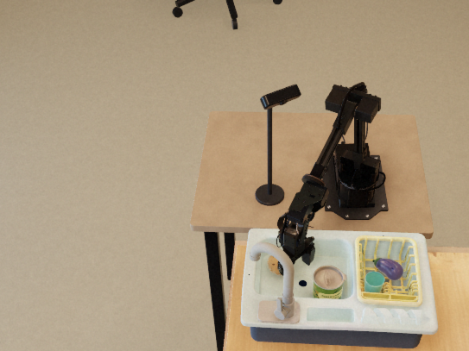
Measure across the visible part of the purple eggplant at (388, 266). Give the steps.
Physical size: about 6.6 cm
Edge pixels: (379, 257), (401, 277)
Size in pixels = sqrt((401 - 379)^2 + (277 - 257)^2) = 30 px
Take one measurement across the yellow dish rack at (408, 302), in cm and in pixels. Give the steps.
Physical size: about 13.4 cm
Edge pixels: (355, 271), (420, 271)
Size in pixels = 420 - 355 = 65 px
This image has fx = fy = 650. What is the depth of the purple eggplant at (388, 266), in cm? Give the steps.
Distance from the camera = focal length * physical size / size in pixels = 650 * 6.6 / 30 = 143.0 cm
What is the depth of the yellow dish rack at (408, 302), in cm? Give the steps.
Distance from the camera = focal length * physical size / size in pixels = 650 * 13.4 / 65 = 134.0 cm
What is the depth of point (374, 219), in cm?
160.8
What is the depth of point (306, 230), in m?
1.30
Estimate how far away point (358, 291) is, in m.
1.32
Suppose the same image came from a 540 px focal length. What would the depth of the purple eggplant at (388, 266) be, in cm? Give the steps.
Distance from the camera = focal length * physical size / size in pixels = 540 * 6.6 / 30 = 118.8 cm
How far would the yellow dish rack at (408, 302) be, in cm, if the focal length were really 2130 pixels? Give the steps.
Distance from the camera = focal length * physical size / size in pixels = 2130 * 13.4 / 65 = 439.1 cm
